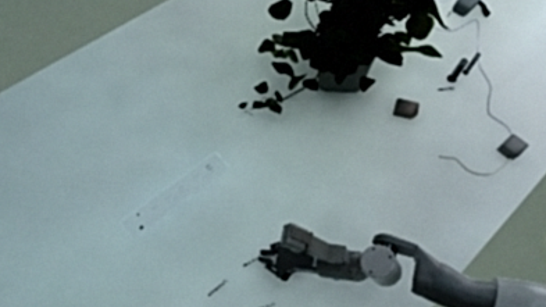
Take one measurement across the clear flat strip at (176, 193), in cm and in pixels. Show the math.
Actual size ≈ 28.8 cm
Opposite edges: (126, 231), (222, 159)
Size in pixels = √((222 − 126)² + (231 − 159)²) = 120 px
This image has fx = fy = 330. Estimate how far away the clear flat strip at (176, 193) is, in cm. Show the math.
Depth = focal length × actual size / size in pixels = 330 × 28.8 / 120 = 79.2 cm
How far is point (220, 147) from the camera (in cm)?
87.9
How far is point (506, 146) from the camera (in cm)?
86.3
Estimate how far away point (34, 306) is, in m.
0.718
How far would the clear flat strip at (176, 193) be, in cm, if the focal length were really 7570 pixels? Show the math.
Depth = focal length × actual size / size in pixels = 7570 × 28.8 / 120 = 1816.8 cm
